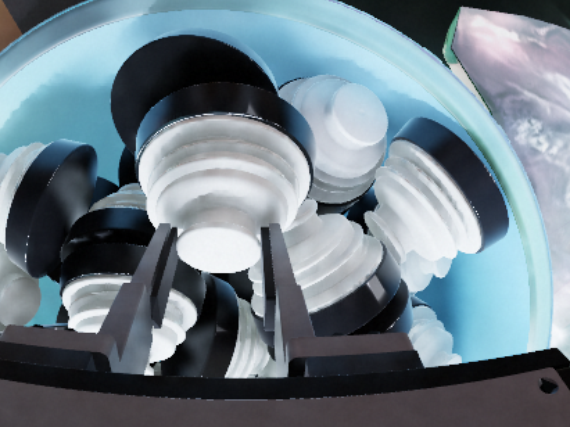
From the camera, how far is point 122,327? Answer: Depth: 4.1 inches.
In terms of distance from the camera, by what margin does point 415,311 exceed point 114,399? Answer: Point 415,311 is 7.9 inches farther back.
Point 376,214 is it farther from camera than point 304,28? Answer: yep
What depth would a depth sensor at the camera report for the lid at 444,201? Answer: Around 7.7 inches.
